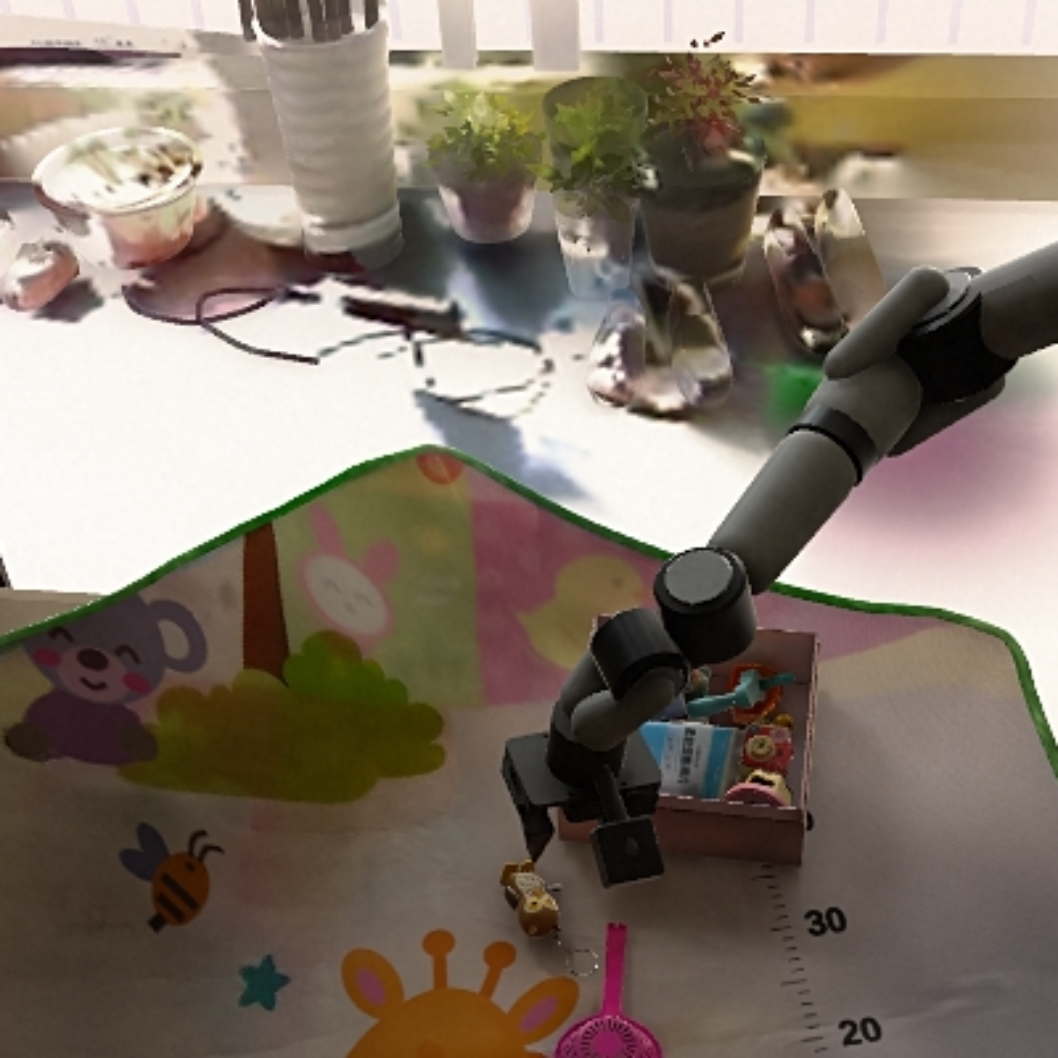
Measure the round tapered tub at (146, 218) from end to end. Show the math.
Real span: about 27.2 cm
Endpoints: (35, 198), (195, 198)
Span in the image = 195 - 35 = 160 px
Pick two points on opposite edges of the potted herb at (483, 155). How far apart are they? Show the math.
Real span: about 25.4 cm
Endpoints: (473, 243), (490, 95)
Span in the image = sqrt((490 - 473)^2 + (243 - 95)^2) = 149 px
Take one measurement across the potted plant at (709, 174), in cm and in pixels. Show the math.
Real span: about 21.0 cm
Endpoints: (632, 160), (761, 184)
Span in the image = sqrt((761 - 632)^2 + (184 - 160)^2) = 131 px
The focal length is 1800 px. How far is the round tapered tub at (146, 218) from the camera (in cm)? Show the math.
Depth = focal length * real span / span in the image = 1800 * 27.2 / 160 = 306.0 cm
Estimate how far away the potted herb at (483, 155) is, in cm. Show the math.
Depth = focal length * real span / span in the image = 1800 * 25.4 / 149 = 306.8 cm
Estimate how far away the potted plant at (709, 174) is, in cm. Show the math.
Depth = focal length * real span / span in the image = 1800 * 21.0 / 131 = 288.5 cm
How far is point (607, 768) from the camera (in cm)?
127.1
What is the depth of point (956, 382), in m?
1.292
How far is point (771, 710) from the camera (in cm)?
157.8
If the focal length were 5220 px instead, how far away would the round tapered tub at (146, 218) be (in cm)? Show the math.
Depth = focal length * real span / span in the image = 5220 * 27.2 / 160 = 887.4 cm
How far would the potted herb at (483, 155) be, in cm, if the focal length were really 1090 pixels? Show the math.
Depth = focal length * real span / span in the image = 1090 * 25.4 / 149 = 185.8 cm
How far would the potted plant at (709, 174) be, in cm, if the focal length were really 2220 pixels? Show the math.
Depth = focal length * real span / span in the image = 2220 * 21.0 / 131 = 355.9 cm
